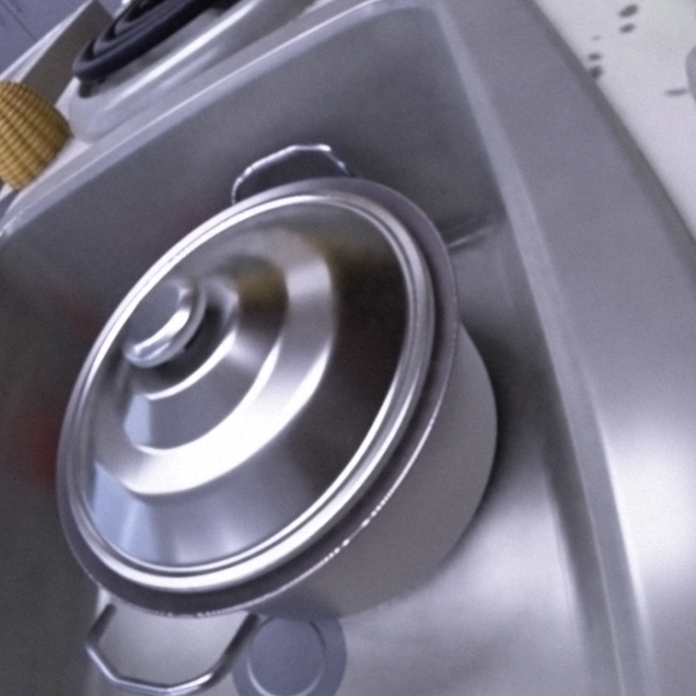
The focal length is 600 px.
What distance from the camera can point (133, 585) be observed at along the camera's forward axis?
9.5 centimetres

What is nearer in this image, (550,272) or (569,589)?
(550,272)

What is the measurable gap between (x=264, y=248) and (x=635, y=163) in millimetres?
74

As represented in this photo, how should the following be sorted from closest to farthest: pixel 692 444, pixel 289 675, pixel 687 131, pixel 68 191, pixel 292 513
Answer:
pixel 692 444, pixel 687 131, pixel 292 513, pixel 289 675, pixel 68 191

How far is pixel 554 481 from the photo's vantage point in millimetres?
117

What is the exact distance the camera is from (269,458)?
0.09 m

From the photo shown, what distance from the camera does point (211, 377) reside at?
96mm

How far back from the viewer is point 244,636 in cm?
8.5

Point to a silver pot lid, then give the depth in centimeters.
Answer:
(297,331), 9.7 centimeters

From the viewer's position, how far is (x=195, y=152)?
0.15 m

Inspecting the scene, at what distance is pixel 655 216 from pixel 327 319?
5.5 centimetres

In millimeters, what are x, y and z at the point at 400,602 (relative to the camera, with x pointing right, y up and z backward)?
(11, -55, -120)

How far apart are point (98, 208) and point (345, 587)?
13.0 centimetres

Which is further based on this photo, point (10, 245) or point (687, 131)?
point (10, 245)

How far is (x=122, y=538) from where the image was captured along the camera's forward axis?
0.10m

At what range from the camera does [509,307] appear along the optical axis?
0.480ft

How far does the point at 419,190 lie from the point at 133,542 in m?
0.12

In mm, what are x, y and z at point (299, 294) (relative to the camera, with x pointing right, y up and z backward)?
(-8, 9, -102)
